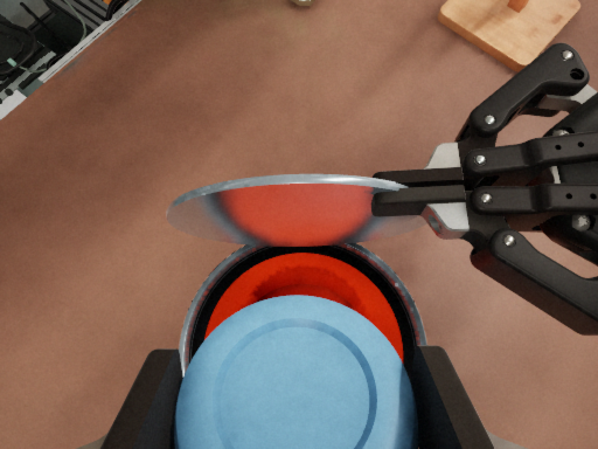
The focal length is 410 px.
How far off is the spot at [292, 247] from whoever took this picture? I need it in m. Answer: 0.307m
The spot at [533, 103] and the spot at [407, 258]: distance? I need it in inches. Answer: 12.9in
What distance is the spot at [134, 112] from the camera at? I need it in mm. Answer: 576mm
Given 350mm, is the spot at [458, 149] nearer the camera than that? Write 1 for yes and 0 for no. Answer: 1
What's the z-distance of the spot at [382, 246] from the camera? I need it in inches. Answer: 20.1in
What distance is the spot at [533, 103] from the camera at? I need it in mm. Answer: 195mm
